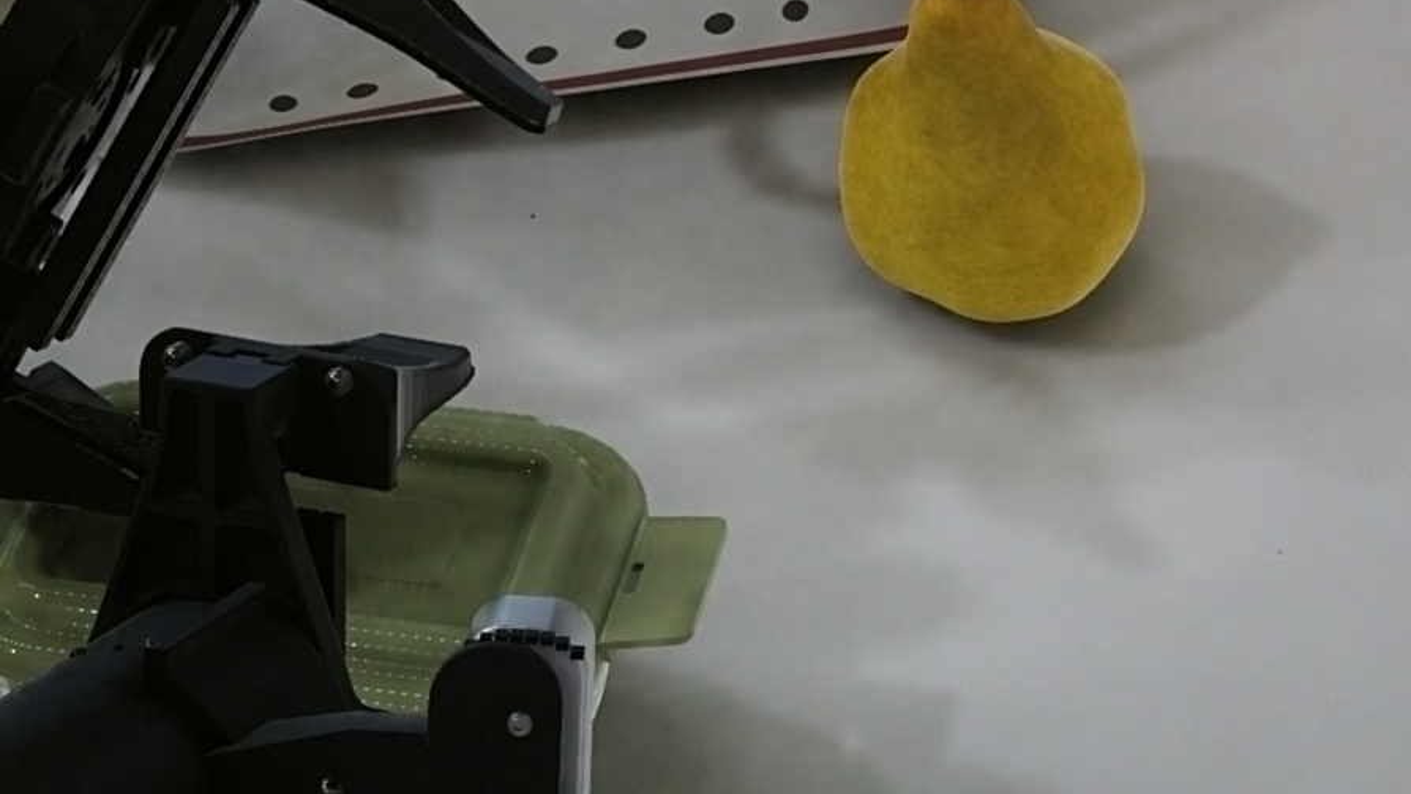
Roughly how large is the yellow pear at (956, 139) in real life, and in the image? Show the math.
Physical size ≈ 7.3 cm
Opposite edges: (863, 75), (1121, 254)
Apparent size = √((1121 − 863)² + (254 − 75)²) = 314 px
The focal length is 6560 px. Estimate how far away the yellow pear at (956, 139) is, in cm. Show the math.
Depth = focal length × physical size / apparent size = 6560 × 7.3 / 314 = 152.5 cm
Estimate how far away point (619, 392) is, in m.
1.54
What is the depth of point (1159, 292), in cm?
156.2
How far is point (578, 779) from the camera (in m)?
1.20
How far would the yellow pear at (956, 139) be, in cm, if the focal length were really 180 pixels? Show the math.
Depth = focal length × physical size / apparent size = 180 × 7.3 / 314 = 4.2 cm
